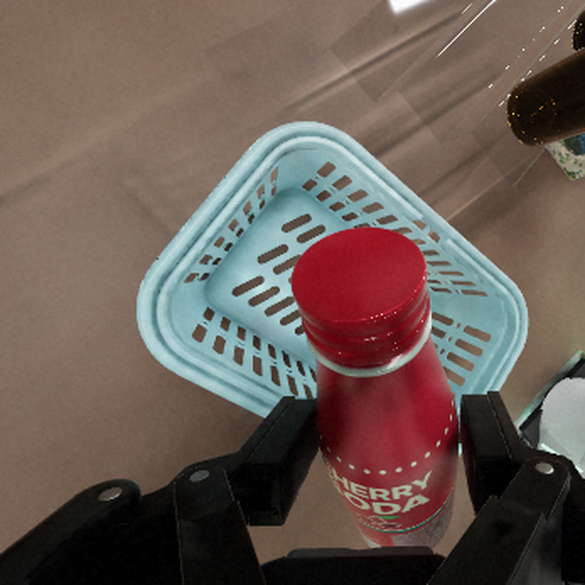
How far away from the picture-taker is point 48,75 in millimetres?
473

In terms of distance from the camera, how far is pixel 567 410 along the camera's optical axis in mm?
518

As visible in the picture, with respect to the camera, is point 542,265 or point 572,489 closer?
point 572,489

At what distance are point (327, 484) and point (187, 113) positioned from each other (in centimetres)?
48.4

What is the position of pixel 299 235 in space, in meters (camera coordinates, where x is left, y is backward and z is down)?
(-0.026, -0.511, -0.073)

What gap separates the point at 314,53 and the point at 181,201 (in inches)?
9.37

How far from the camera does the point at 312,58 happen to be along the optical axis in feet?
1.599

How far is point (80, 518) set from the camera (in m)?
0.110

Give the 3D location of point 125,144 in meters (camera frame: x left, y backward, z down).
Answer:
(0.149, -0.485, -0.157)

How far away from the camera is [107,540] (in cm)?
11.2

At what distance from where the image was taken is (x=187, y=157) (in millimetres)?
491

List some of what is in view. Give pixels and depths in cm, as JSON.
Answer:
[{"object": "clear plastic stand", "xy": [513, 16], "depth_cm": 41.0}, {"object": "light blue plastic basket", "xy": [172, 299], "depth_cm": 34.8}]

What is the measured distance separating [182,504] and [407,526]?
9.2 cm

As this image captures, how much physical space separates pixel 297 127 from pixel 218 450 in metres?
0.387

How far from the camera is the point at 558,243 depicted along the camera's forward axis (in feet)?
1.799

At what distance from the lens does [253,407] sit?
34.3 cm
